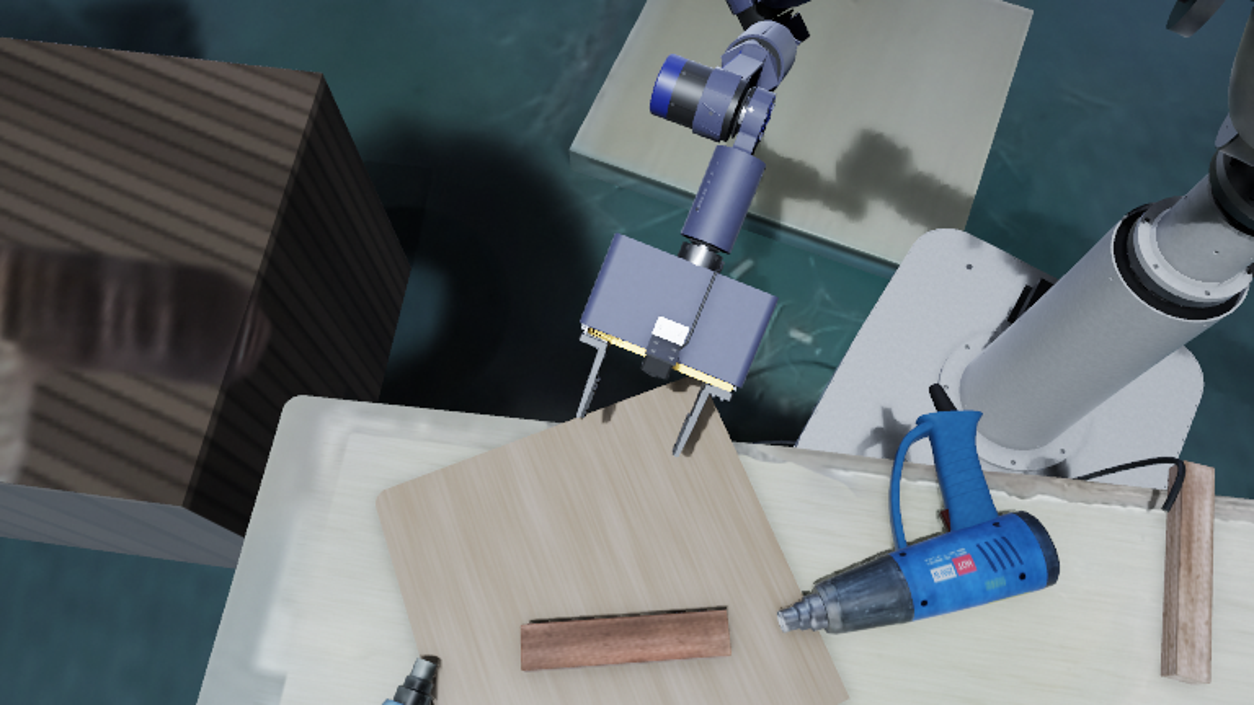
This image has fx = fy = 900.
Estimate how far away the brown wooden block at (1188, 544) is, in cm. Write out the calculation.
Real span ≈ 21.5 cm
Edges: (1185, 683), (1190, 462)
Span in the image = √((1190 - 1185)² + (683 - 462)²) = 221 px
Depth = focal length · real span / span in the image = 900 · 21.5 / 221 = 87.6 cm
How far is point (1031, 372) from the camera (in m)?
1.291
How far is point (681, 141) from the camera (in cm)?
200.8
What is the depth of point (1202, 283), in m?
1.009
